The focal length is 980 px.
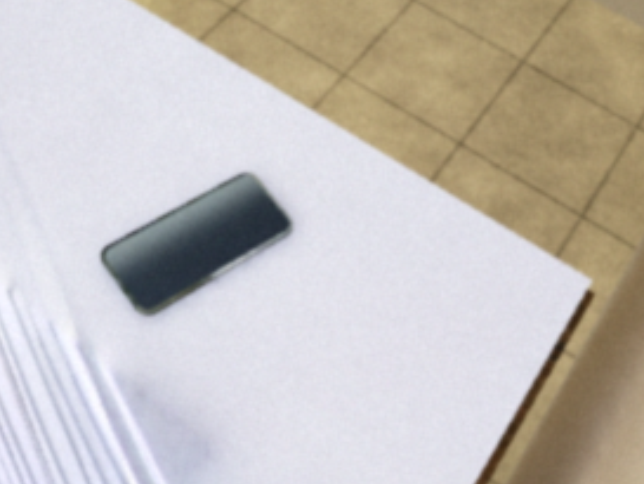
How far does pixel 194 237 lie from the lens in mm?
923

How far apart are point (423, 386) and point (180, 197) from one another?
295 mm

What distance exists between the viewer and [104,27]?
1055mm

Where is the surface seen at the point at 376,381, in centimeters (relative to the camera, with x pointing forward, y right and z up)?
(87.7, 4.9, -12.4)

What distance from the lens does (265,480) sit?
824 mm

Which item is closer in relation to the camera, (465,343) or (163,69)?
(465,343)

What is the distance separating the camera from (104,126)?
3.245 ft

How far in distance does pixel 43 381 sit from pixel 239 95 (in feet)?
1.15

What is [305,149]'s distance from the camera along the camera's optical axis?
99.8cm

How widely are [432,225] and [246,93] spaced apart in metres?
0.24

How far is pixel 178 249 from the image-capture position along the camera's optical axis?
3.003ft

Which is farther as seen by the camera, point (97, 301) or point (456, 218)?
point (456, 218)

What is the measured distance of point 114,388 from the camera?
854mm

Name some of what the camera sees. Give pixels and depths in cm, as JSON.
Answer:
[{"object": "phone", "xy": [230, 220], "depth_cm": 93.6}]

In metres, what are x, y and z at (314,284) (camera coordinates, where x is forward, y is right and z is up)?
(0.921, -0.006, -0.039)

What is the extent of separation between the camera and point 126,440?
83.4 cm

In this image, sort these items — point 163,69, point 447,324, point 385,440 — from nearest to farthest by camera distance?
1. point 385,440
2. point 447,324
3. point 163,69

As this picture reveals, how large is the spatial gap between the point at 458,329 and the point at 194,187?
0.29 metres
